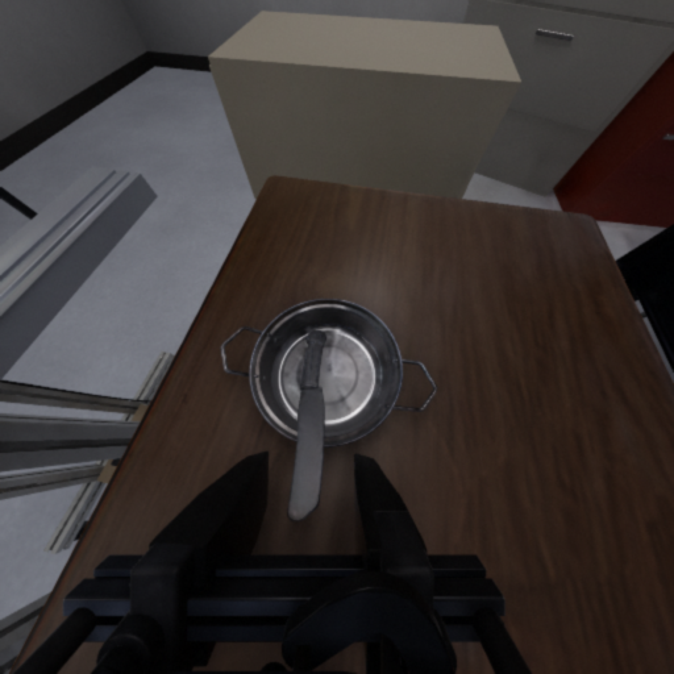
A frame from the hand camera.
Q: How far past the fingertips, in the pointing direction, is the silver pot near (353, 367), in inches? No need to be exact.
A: 3
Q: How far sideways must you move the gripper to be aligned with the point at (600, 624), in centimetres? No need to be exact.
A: right 15
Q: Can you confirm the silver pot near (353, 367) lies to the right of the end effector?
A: Yes
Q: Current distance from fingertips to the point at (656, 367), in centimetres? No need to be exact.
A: 28
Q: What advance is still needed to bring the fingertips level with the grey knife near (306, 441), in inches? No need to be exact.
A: 1
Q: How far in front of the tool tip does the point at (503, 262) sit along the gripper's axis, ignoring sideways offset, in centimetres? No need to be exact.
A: 12
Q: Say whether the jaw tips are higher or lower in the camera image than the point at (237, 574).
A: Higher
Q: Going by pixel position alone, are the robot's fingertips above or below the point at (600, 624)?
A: Above
